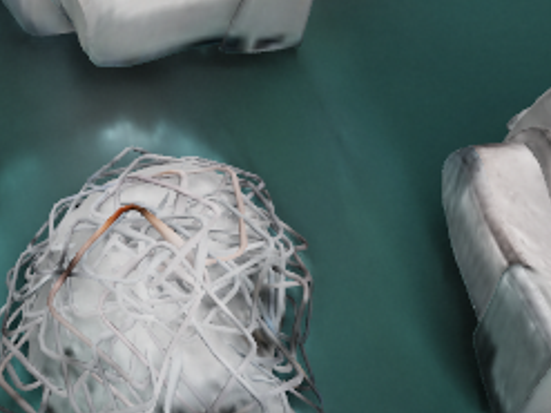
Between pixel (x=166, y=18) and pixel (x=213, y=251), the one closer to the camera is pixel (x=213, y=251).
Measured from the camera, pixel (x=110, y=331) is 29.3 cm away.
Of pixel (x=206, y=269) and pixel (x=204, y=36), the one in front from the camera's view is pixel (x=206, y=269).
